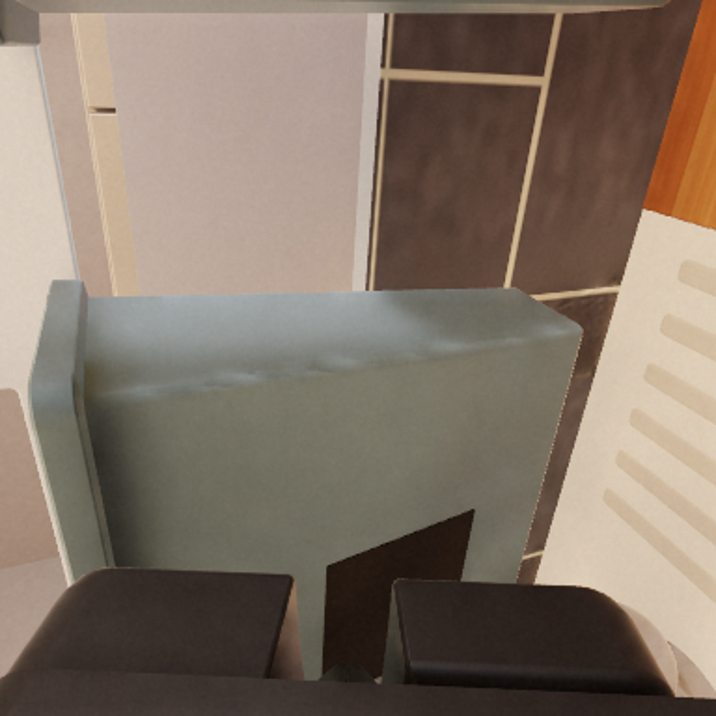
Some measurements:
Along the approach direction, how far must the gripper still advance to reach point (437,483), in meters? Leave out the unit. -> 0.023
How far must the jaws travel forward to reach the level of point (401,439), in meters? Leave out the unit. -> 0.014
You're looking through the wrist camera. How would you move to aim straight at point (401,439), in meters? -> right: 0.013 / up: 0.063
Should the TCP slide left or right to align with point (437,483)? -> right
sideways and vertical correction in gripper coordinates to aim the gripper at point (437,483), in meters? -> right: 0.023 / up: 0.044
